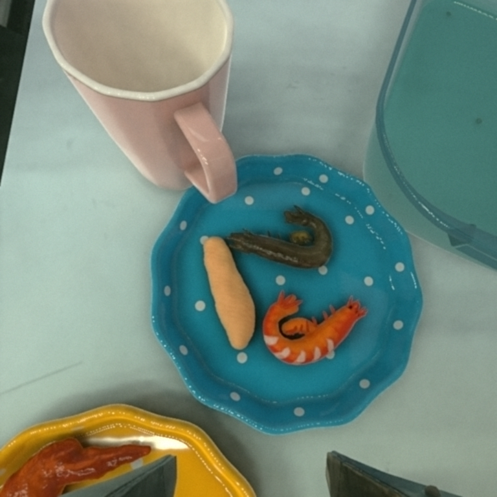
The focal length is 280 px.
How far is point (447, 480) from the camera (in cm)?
20.0
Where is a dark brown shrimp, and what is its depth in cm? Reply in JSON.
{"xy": [266, 244], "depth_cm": 20.2}
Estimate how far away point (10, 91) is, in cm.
24.2
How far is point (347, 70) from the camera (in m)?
0.276
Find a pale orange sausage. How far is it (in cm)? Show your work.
Location: (238, 305)
Edges: (208, 238), (248, 341)
Size in the image = sqrt((248 - 208)^2 + (341 - 238)^2) = 110 px
True size: about 7.8 cm
Distance = focal length * true size / size in the image = 280 * 7.8 / 110 = 19.9 cm
